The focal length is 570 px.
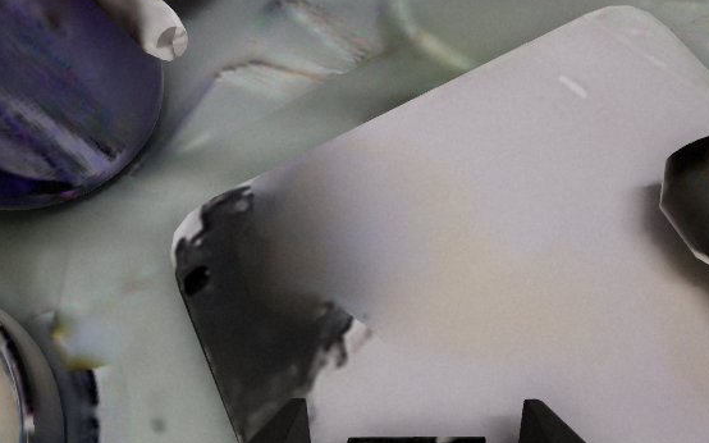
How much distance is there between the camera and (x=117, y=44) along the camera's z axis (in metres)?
0.131

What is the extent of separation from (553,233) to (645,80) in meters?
0.052

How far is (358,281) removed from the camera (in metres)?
0.130

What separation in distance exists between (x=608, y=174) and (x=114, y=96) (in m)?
0.118

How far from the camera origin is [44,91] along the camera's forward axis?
12.0 centimetres

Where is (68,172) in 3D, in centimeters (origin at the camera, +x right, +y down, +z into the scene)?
(-6.8, -1.1, 14.1)

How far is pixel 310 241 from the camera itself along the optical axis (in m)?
0.136

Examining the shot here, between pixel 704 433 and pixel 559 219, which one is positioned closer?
pixel 704 433

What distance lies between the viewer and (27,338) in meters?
0.134

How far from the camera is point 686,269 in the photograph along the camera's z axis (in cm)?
12.4

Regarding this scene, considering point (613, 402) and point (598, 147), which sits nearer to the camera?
point (613, 402)

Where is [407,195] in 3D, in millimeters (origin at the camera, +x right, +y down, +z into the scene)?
(13, -6, 139)

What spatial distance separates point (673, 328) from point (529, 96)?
6.7 centimetres

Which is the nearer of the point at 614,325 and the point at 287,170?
the point at 614,325

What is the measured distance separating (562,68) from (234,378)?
0.113 meters

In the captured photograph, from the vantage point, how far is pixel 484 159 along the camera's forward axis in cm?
14.1

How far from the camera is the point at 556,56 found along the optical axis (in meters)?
0.152

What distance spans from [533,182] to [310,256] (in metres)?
0.056

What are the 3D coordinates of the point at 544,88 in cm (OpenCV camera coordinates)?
(4.9, -3.4, 14.8)

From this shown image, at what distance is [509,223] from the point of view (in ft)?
0.436
